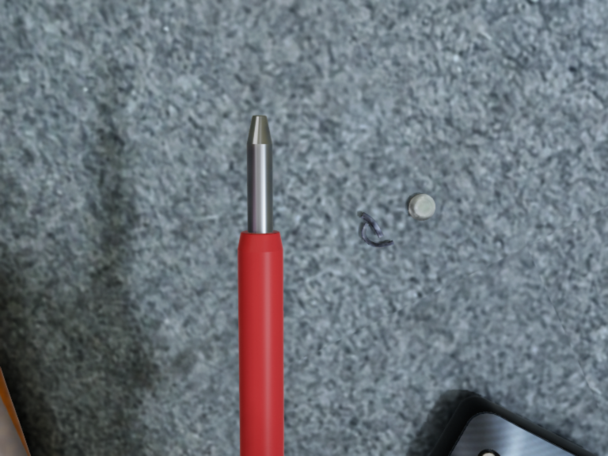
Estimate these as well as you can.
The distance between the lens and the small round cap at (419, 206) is 14.9 centimetres.
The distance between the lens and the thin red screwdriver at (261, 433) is 9.2 centimetres.
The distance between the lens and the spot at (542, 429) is 15.4 centimetres.
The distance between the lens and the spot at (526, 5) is 14.6 centimetres.
